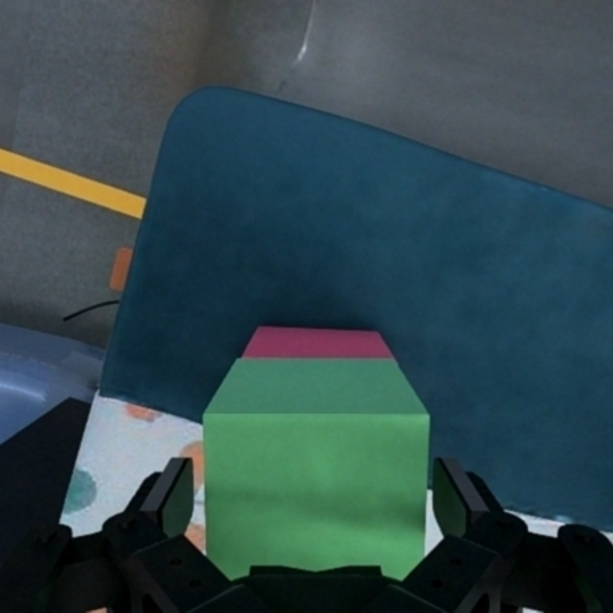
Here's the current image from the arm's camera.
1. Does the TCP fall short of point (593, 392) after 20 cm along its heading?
No
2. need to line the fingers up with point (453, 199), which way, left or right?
right
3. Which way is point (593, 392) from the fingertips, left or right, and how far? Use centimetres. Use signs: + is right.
+16.7
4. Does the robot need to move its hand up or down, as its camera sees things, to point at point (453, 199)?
up
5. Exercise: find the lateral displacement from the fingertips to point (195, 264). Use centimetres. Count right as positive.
-6.7
